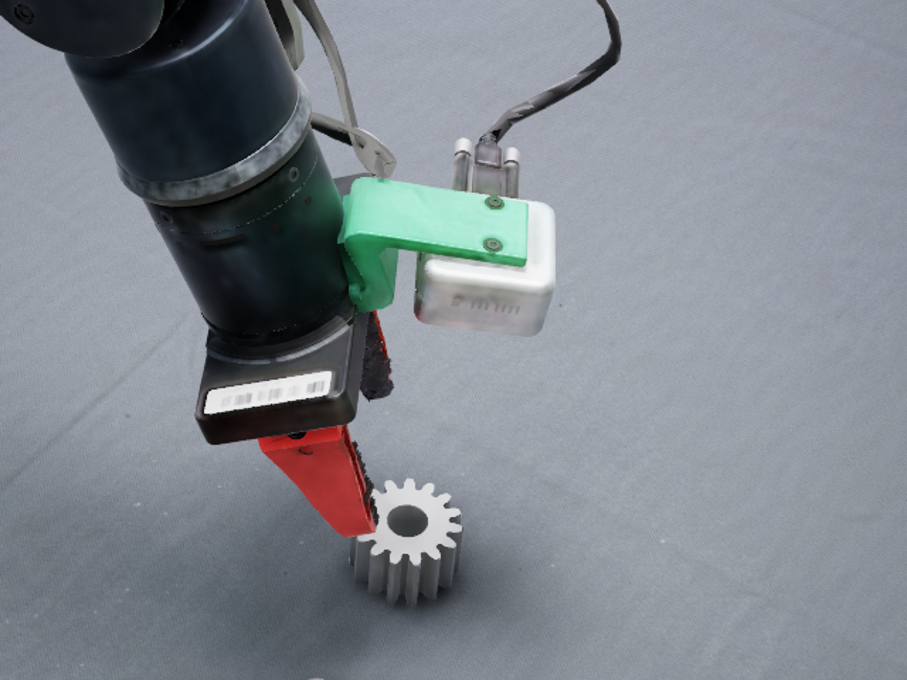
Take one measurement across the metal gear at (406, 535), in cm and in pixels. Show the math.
True size ≈ 4.4 cm
Opposite edges: (399, 594), (413, 479)
Size in pixels = sqrt((413 - 399)^2 + (594 - 479)^2) = 116 px
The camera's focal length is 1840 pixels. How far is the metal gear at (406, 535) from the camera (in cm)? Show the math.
Depth = focal length * true size / size in pixels = 1840 * 4.4 / 116 = 69.8 cm
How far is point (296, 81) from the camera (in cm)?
55.4
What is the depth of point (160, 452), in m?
0.74
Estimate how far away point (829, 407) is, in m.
0.79
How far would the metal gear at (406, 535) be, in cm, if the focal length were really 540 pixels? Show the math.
Depth = focal length * true size / size in pixels = 540 * 4.4 / 116 = 20.5 cm
